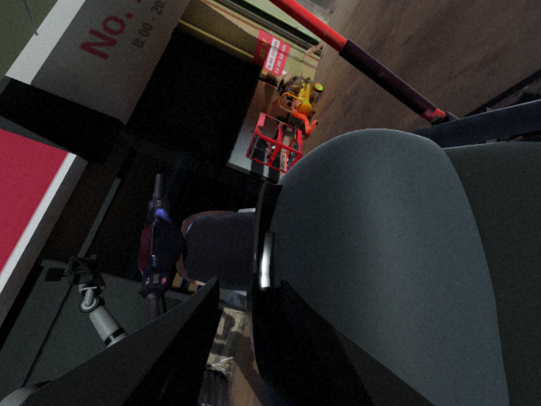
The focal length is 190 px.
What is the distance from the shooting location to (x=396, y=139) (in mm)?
132

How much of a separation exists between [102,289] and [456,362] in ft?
3.254

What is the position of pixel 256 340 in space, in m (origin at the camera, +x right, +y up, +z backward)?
(-0.009, -0.076, -0.098)

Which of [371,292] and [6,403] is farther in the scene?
[6,403]

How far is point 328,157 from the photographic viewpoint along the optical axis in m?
0.150

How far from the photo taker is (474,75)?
898mm

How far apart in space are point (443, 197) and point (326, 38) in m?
0.718

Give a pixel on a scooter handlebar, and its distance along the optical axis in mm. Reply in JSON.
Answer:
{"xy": [165, 237], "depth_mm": 698}

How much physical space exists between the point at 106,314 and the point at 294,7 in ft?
4.005

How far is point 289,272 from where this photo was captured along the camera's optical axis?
6.64 inches

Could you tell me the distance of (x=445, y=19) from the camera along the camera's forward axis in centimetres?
117.1

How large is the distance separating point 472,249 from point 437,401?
0.242 ft

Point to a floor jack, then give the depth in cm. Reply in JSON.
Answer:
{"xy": [441, 117], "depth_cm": 71.4}

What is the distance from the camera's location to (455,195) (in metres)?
0.119

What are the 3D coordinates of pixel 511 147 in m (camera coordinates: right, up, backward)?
(0.154, 0.035, -0.140)

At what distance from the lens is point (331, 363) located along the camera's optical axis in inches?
1.78

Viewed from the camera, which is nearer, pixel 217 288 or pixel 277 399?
pixel 217 288

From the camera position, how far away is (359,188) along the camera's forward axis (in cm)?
11.9

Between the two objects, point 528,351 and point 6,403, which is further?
point 6,403
